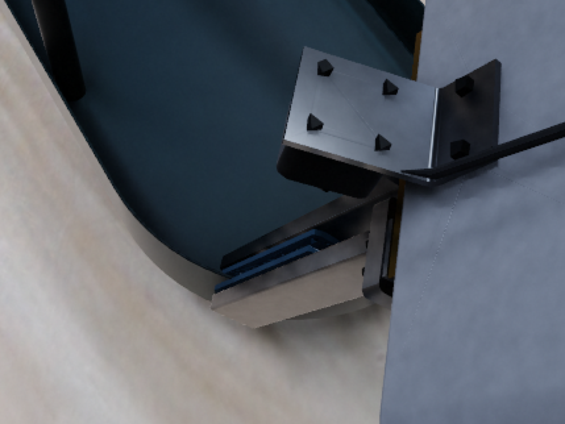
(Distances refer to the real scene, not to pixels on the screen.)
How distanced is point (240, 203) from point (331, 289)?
89 mm

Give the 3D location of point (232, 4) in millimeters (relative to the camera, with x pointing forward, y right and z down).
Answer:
(361, -23, -97)

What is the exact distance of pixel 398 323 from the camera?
16.4cm

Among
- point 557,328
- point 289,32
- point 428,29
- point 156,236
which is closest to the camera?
point 557,328

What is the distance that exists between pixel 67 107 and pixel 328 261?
13.0cm

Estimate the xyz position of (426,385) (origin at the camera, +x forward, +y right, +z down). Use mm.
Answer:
(149, 28, 34)

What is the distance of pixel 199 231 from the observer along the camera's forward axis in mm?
303

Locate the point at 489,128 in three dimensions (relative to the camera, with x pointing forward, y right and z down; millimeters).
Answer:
(162, 44, -18)

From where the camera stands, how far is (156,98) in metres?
0.333

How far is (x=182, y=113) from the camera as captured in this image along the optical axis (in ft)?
1.082

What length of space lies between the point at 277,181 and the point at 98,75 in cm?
9.3

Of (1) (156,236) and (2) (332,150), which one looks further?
(1) (156,236)

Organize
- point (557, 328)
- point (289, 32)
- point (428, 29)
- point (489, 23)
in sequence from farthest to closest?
point (289, 32) → point (428, 29) → point (489, 23) → point (557, 328)

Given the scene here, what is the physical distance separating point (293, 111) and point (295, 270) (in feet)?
0.244

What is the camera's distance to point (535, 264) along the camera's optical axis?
13.9cm

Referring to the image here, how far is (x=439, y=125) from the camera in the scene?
0.581 feet

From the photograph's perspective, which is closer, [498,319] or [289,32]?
[498,319]

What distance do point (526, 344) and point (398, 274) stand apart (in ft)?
0.140

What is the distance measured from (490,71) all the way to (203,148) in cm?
17.1

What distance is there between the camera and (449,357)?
14.7cm

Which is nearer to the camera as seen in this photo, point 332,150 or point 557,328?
point 557,328

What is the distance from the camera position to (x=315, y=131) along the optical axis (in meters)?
0.169

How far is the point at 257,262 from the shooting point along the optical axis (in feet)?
0.846
